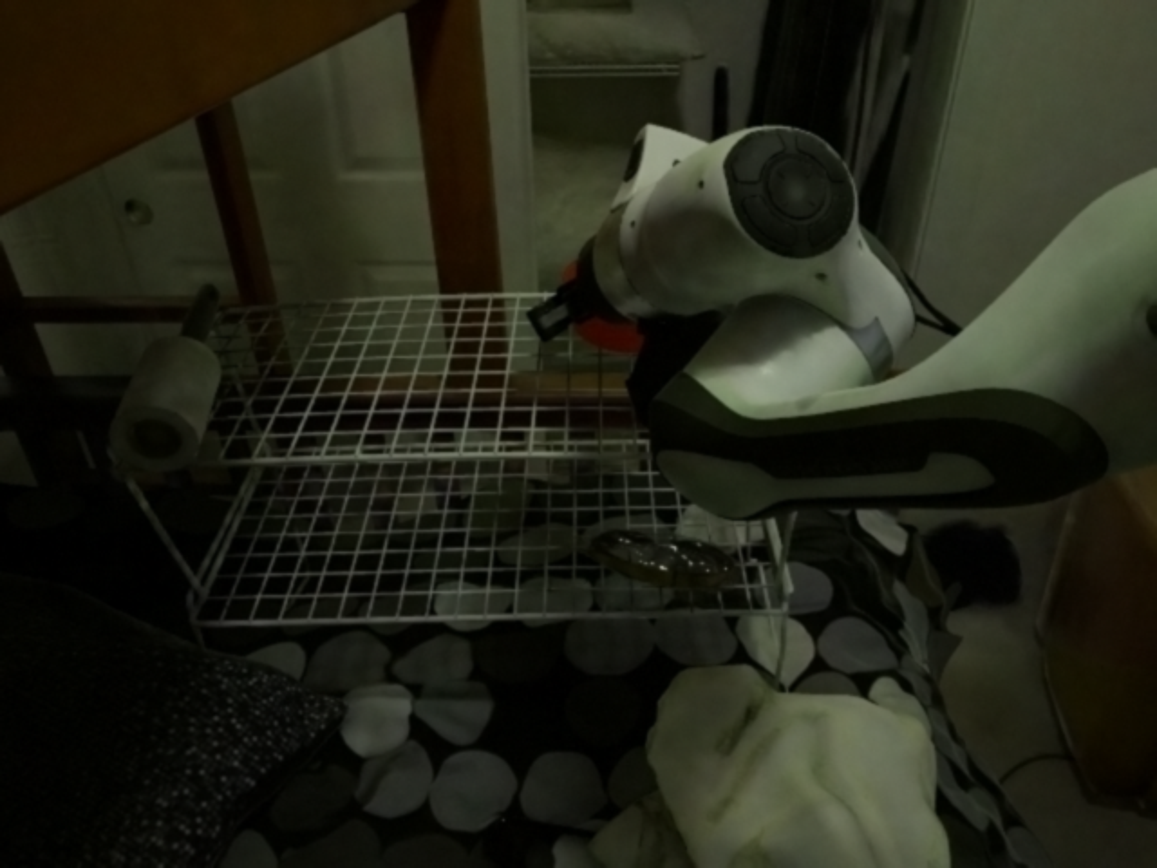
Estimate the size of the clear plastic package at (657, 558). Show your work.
Real span: about 16.8 cm
Opposite edges: (564, 540), (740, 574)
Span in the image = sqrt((740 - 564)^2 + (574 - 540)^2) = 179 px
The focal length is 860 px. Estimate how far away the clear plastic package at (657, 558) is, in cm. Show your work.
Depth = focal length * real span / span in the image = 860 * 16.8 / 179 = 80.7 cm
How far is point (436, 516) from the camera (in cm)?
123.5
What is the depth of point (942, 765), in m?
0.86
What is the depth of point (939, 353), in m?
0.35
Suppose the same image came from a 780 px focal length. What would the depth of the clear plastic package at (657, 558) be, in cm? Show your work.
Depth = focal length * real span / span in the image = 780 * 16.8 / 179 = 73.2 cm
